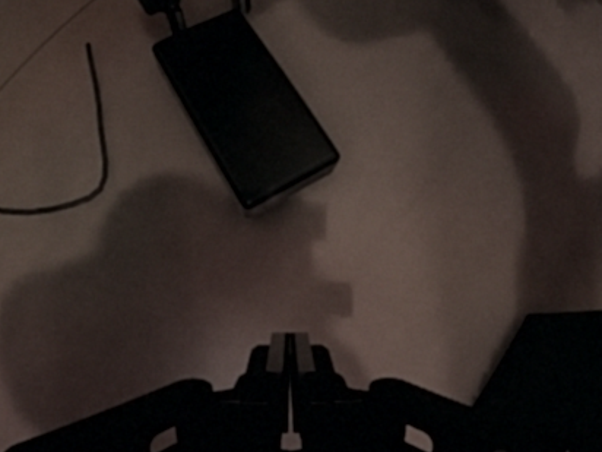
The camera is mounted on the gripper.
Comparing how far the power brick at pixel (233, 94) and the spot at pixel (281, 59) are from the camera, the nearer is the power brick at pixel (233, 94).
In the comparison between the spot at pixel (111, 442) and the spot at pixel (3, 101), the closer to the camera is the spot at pixel (111, 442).
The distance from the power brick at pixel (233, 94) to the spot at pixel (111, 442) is 30 cm.
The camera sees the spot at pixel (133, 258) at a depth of 33 cm.
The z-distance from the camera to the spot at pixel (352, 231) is 36 cm.
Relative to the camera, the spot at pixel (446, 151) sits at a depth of 39 cm.
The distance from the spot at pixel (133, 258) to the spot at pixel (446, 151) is 31 cm.
